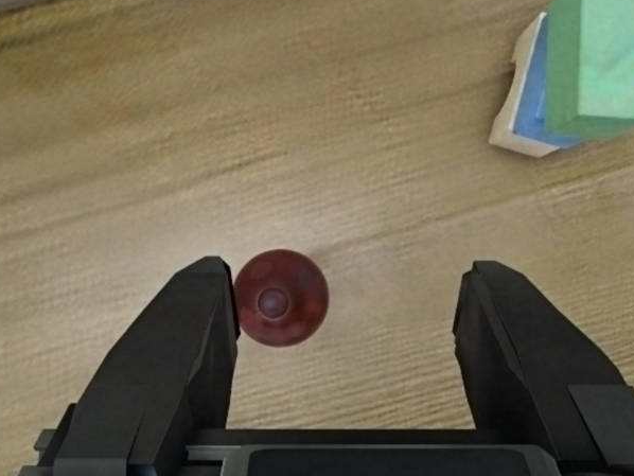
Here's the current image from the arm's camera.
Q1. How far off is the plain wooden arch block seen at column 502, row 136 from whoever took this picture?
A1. 0.254 metres

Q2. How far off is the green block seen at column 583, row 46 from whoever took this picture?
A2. 0.184 metres

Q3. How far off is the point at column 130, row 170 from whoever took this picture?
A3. 0.269 metres

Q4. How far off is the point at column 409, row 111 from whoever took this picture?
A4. 0.272 metres

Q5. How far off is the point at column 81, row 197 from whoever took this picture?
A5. 0.269 metres

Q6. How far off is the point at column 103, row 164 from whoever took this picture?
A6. 0.270 metres

